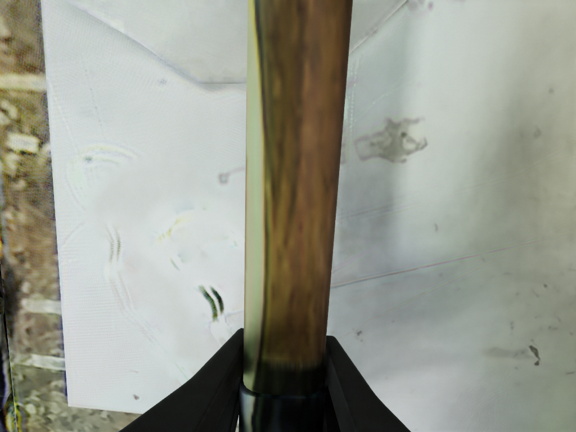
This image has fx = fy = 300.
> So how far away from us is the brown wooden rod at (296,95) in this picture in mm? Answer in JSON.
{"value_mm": 72}
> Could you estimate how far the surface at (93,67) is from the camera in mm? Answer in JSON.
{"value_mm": 140}
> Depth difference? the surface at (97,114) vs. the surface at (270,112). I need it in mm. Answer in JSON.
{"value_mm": 71}
